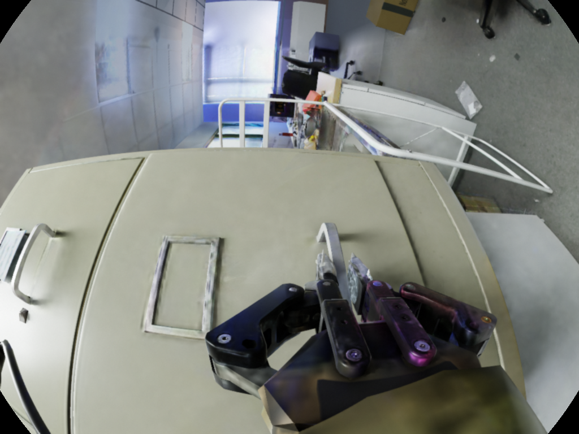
Q1. How far is the spot at pixel 430,157 away from the spot at pixel 474,282 (centimetres)? Return JSON.
A1. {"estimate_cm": 32.1}

Q2. distance camera the plastic bag near 472,109
(in centimetres) Return JSON.
A2. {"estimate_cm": 97.4}

Q3. Estimate depth: the spot at pixel 523,334. (in centimetres) Return JSON.
A3. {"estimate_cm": 21.4}

Q4. If I drew a straight line from the plastic bag near 472,109 to the spot at pixel 173,209, how long would it be (centimetres)? Return JSON.
A4. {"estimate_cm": 155.6}

Q5. What is the distance between the camera and the spot at pixel 368,251 (centimetres)? Return JSON.
A5. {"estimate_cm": 20.2}

